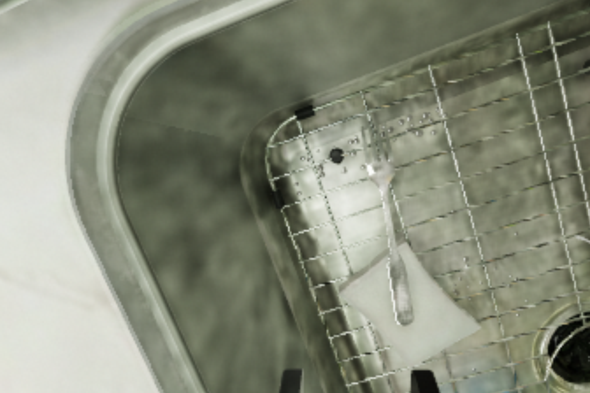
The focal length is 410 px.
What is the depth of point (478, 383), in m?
0.44
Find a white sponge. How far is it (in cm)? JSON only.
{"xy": [422, 339], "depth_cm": 37.7}
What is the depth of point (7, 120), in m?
0.15
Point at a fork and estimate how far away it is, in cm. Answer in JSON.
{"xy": [385, 167], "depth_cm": 34.8}
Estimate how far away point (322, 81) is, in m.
0.31
